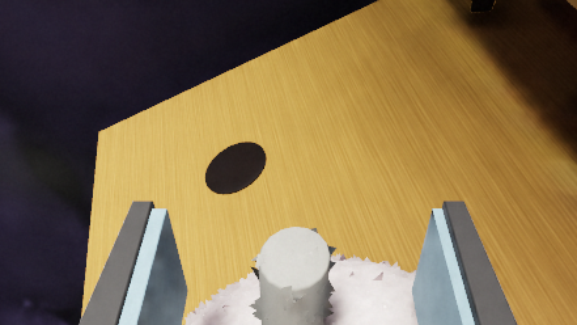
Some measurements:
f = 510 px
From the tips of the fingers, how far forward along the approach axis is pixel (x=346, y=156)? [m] About 0.246 m
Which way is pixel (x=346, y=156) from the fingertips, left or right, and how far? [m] 0.037 m to the right
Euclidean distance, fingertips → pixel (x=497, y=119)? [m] About 0.308 m
